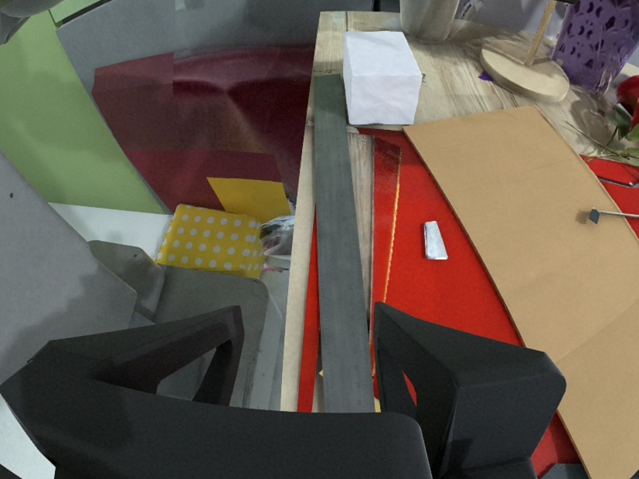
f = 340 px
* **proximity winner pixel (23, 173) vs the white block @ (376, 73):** white block @ (376, 73)
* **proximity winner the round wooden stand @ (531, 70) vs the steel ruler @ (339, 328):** steel ruler
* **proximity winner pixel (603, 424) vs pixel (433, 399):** pixel (433, 399)
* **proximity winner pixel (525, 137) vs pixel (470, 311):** pixel (470, 311)
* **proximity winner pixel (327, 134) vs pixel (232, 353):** pixel (232, 353)
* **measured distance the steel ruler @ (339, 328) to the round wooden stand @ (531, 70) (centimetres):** 36.9
